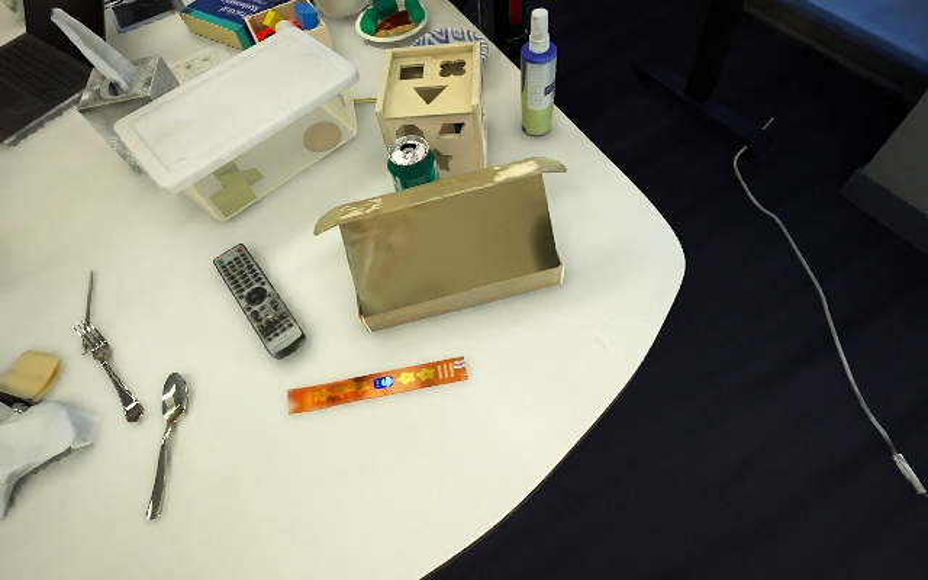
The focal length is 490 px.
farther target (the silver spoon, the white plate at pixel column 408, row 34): the white plate
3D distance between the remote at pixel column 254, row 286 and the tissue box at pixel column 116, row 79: 396 mm
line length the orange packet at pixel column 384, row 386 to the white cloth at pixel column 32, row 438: 415 mm
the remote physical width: 51 mm
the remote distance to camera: 679 mm
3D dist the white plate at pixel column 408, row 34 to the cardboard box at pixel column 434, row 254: 596 mm
